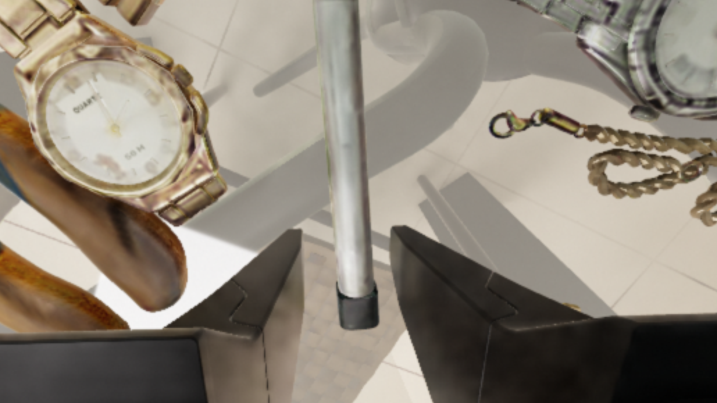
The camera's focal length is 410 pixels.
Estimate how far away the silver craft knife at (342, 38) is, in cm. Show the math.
Physical size ≈ 1.2 cm
Edges: (315, 41), (361, 36)
Size in the image = √((361 - 315)² + (41 - 36)²) = 46 px
Depth = focal length × physical size / size in the image = 410 × 1.2 / 46 = 10.7 cm
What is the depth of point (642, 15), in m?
0.10
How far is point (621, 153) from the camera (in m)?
0.13
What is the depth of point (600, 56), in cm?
10.8
